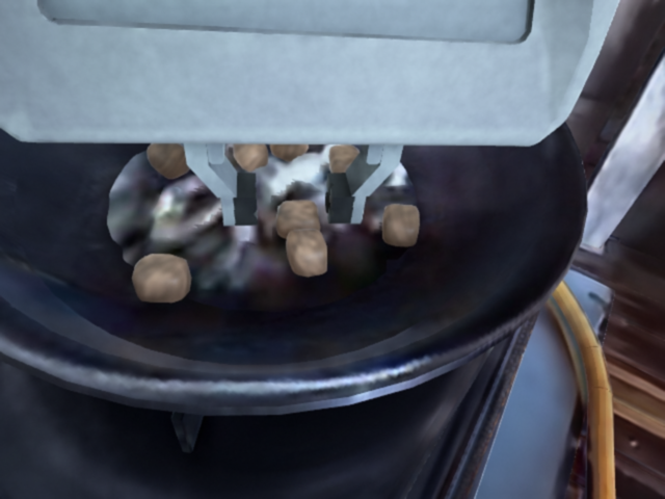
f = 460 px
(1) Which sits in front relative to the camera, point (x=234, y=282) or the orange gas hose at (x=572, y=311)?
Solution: Point (x=234, y=282) sits closer.
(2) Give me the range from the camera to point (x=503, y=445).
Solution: Estimated at 30.6cm.
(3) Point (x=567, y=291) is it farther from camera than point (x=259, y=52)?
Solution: Yes.
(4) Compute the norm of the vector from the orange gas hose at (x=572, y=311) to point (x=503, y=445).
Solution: Best guess: 13.2cm.
